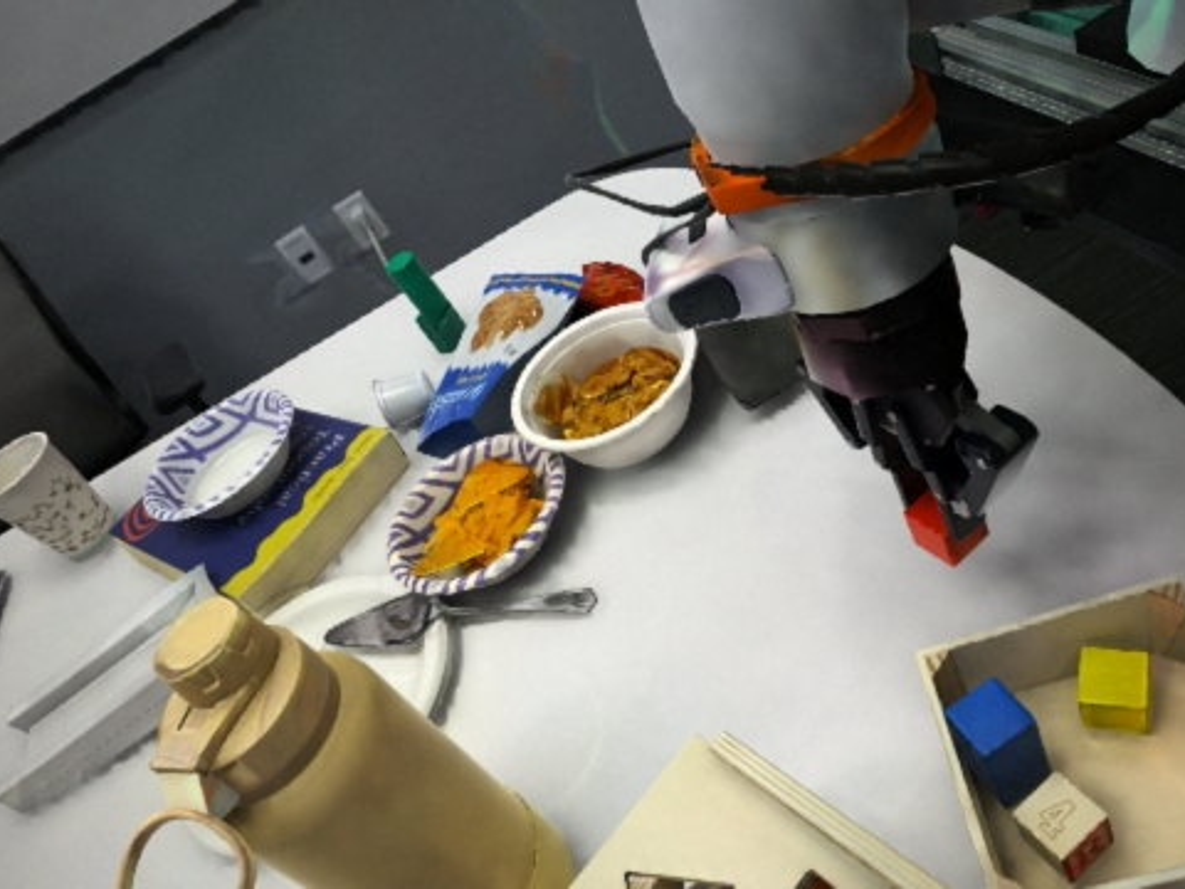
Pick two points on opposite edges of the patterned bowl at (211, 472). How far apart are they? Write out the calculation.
Actual size ≈ 14.4 cm
Opposite edges: (164, 520), (288, 396)
Size in pixels = √((288 - 164)² + (520 - 396)²) = 175 px
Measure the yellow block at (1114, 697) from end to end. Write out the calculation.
Actual size ≈ 3.9 cm
Opposite edges: (1112, 730), (1119, 649)
Size in pixels = √((1119 - 1112)² + (730 - 649)²) = 81 px
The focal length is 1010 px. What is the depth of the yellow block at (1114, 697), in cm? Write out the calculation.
Depth = focal length × actual size / size in pixels = 1010 × 3.9 / 81 = 48.6 cm
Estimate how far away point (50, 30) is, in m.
1.731
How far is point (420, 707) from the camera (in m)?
0.668
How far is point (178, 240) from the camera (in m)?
2.017
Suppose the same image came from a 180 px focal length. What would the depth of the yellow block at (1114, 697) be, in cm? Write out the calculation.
Depth = focal length × actual size / size in pixels = 180 × 3.9 / 81 = 8.7 cm
